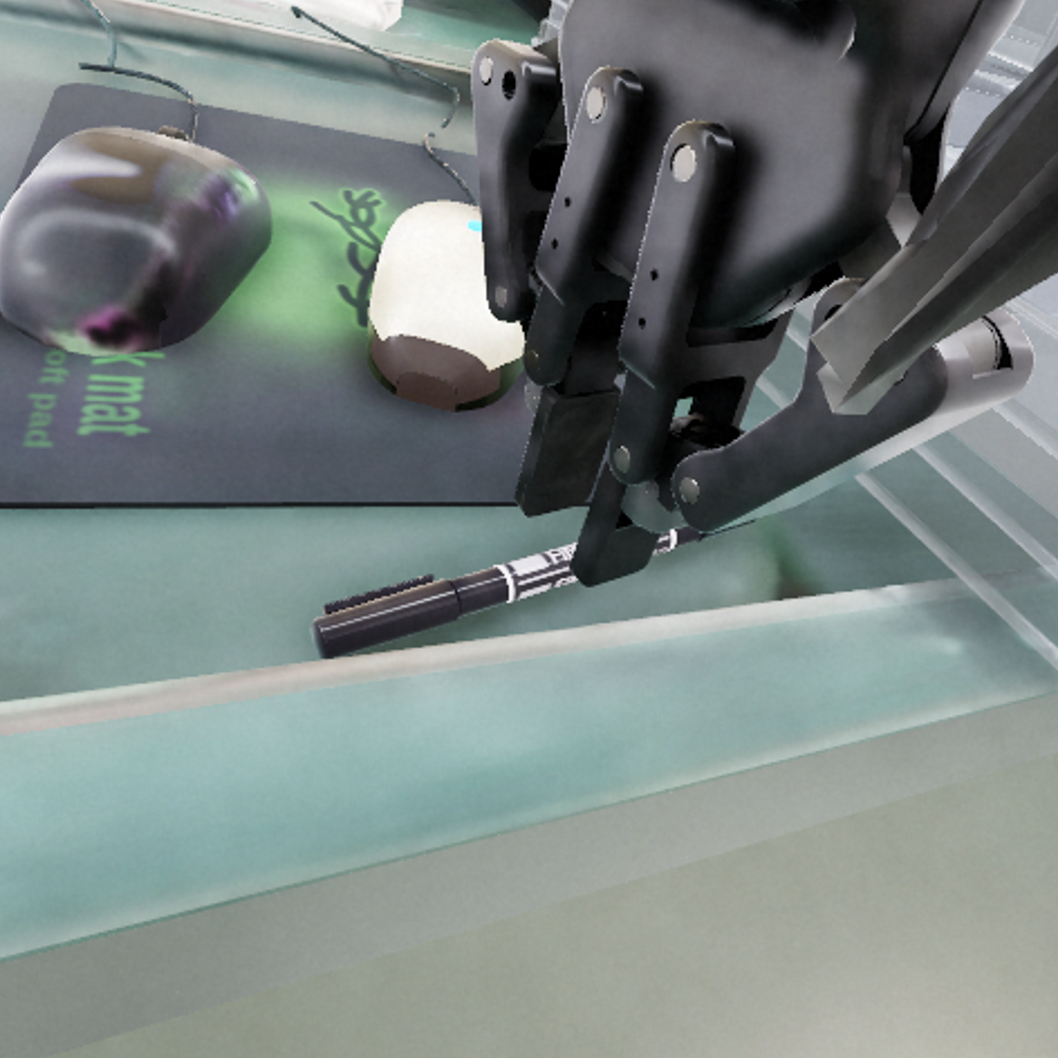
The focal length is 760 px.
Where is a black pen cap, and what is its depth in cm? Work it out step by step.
Pixel: (364, 633)
Endpoints: (311, 636), (455, 594)
Apparent size = √((455 − 311)² + (636 − 594)²) = 150 px
Real size ≈ 3.3 cm
Distance = focal length × real size / apparent size = 760 × 3.3 / 150 = 16.7 cm
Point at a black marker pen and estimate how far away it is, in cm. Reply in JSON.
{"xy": [550, 577], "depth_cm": 19.8}
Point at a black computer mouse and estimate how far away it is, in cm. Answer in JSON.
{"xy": [122, 281], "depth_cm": 21.1}
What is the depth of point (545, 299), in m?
0.167
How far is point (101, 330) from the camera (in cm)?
21.2
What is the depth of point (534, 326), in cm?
17.3
